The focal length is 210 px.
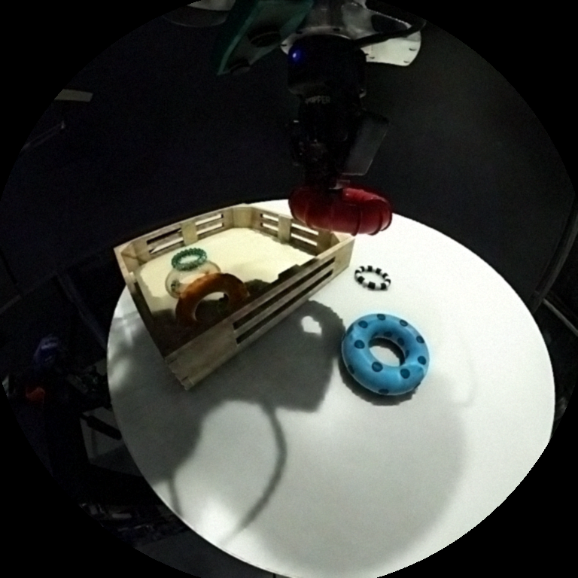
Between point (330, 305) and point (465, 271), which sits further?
point (465, 271)

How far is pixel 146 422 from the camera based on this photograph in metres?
0.125

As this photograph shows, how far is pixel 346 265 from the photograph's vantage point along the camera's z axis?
33.2cm

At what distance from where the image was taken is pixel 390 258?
0.384 m

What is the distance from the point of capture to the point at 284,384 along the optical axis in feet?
0.573

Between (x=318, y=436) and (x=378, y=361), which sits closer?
(x=318, y=436)

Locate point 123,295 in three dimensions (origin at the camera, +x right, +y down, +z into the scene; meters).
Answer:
(-0.259, 0.010, 0.254)

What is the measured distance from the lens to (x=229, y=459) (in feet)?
0.381

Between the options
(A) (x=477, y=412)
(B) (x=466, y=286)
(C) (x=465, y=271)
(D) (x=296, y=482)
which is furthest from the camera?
(C) (x=465, y=271)

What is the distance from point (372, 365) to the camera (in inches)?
6.33

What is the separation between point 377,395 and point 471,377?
13.8 cm

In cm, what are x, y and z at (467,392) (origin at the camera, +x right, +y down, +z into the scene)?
(20.1, 11.7, 15.2)

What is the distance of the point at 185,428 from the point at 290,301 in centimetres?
17.8

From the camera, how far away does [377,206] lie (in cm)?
14.3

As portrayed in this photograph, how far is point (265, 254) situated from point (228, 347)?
0.688ft

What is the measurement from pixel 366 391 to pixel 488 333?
25.5 centimetres

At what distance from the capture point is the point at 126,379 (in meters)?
0.154
